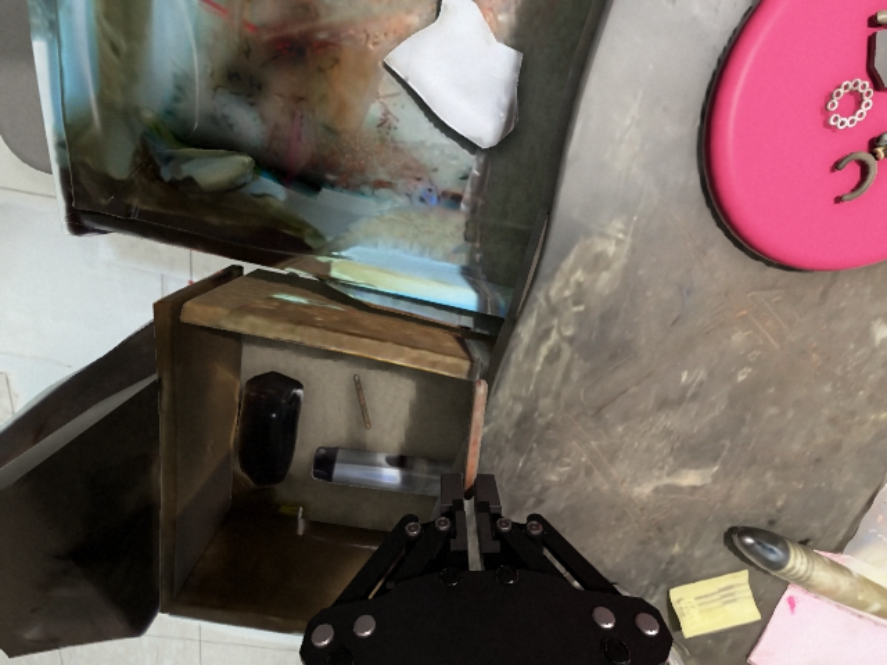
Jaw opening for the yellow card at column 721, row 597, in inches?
1.8 inches
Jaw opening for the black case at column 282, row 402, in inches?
1.7 inches
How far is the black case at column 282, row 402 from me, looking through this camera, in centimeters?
30.6 centimeters
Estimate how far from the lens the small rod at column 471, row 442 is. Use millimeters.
157 millimeters
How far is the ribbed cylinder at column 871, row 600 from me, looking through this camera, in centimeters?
23.9 centimeters
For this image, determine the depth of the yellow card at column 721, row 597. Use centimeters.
25.2 centimeters
